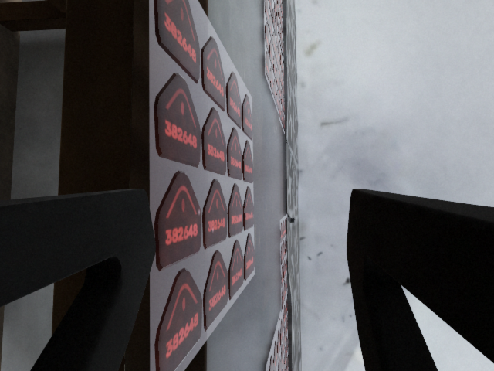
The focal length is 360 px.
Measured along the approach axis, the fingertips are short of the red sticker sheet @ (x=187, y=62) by 2.3 inches.
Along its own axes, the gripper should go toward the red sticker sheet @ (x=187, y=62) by 0.9 inches left and 1.0 inches up.
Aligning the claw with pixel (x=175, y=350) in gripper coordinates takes 0.9 inches left and 1.8 inches down.
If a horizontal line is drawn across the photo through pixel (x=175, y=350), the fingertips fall above it.
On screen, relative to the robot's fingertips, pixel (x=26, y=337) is lower.
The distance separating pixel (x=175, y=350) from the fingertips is 2.1 inches.
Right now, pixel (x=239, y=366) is 6.2 inches from the gripper tips.
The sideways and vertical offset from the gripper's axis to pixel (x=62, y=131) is 4.7 inches left and 0.7 inches down.
